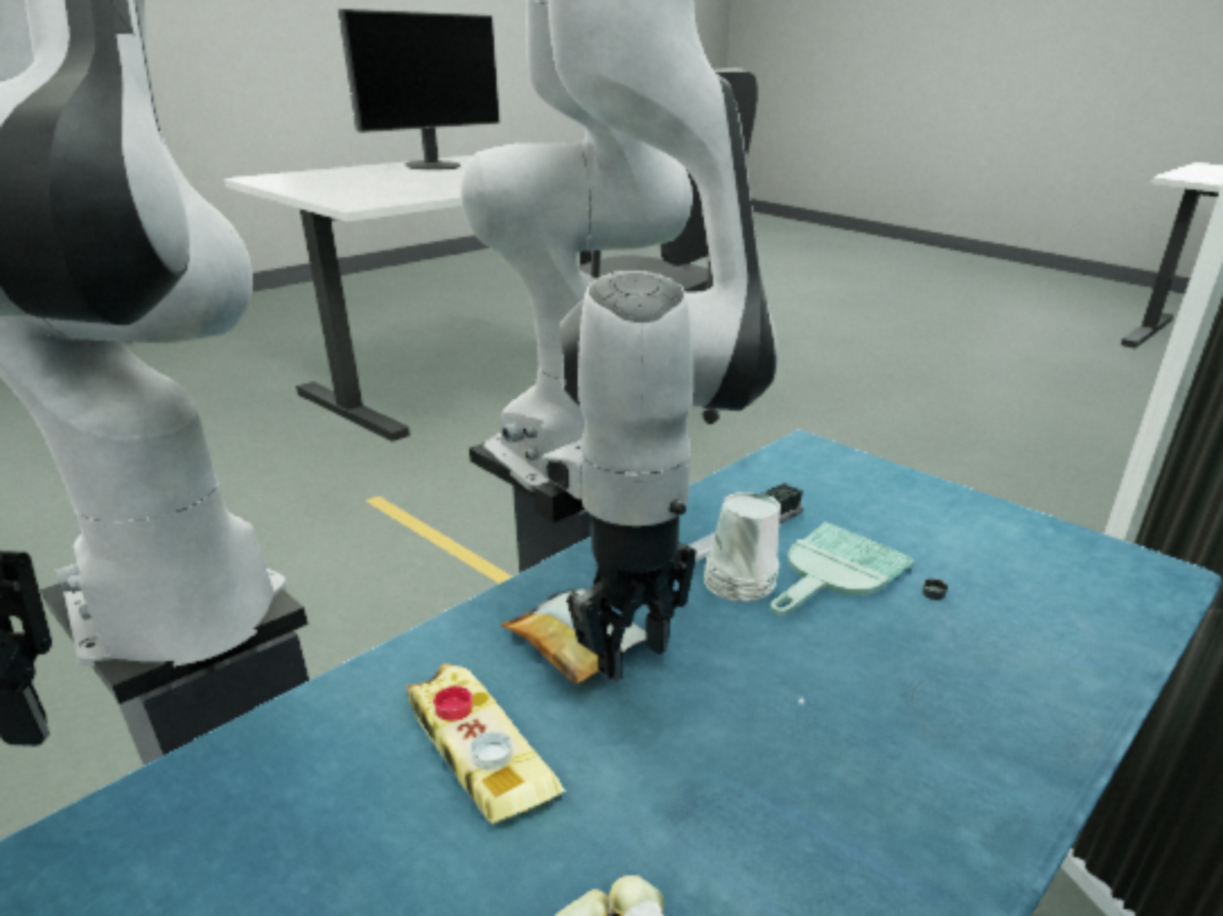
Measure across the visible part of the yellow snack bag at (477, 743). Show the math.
Physical span: about 6.0 cm
Endpoints: (449, 765), (509, 720)
Span in the image = sqrt((509 - 449)^2 + (765 - 720)^2) = 75 px
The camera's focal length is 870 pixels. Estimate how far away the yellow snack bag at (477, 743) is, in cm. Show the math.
Depth = focal length * physical span / span in the image = 870 * 6.0 / 75 = 69.6 cm
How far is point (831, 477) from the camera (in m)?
1.185
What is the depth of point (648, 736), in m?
0.745
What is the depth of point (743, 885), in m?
0.621
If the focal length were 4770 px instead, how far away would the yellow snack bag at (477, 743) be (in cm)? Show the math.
Depth = focal length * physical span / span in the image = 4770 * 6.0 / 75 = 381.6 cm
